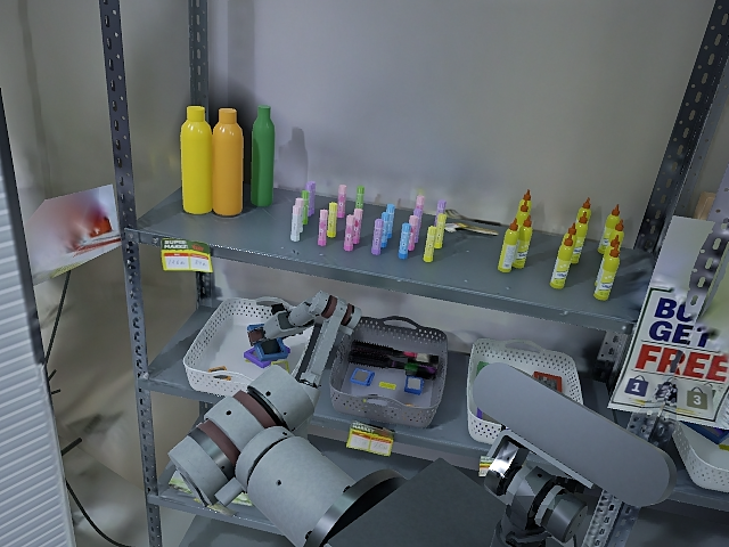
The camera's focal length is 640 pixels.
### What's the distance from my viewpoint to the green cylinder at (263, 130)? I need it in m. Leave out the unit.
1.43

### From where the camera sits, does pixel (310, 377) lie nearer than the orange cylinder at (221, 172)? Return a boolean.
True

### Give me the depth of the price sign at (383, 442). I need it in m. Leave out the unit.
1.46

